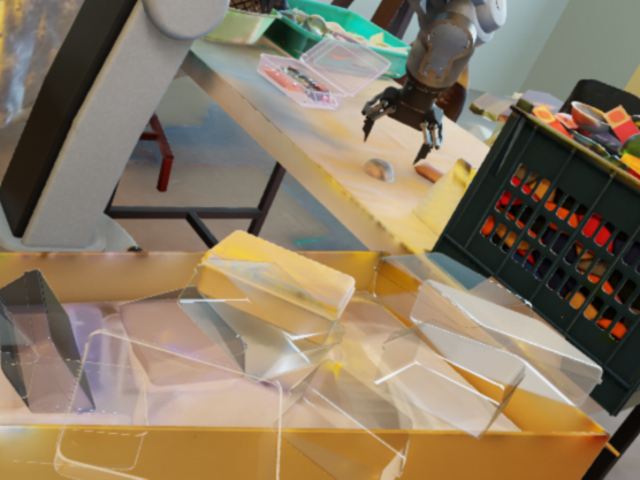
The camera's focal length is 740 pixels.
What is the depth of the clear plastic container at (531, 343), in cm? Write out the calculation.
Real span ≈ 18.4 cm
Edges: (419, 286), (590, 392)
Apparent span = √((590 - 419)² + (392 - 286)²) = 201 px
Depth = focal length × real span / apparent span = 740 × 18.4 / 201 = 67.7 cm
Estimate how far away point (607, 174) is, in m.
0.817
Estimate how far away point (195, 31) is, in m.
1.191
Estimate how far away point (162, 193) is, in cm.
243.4
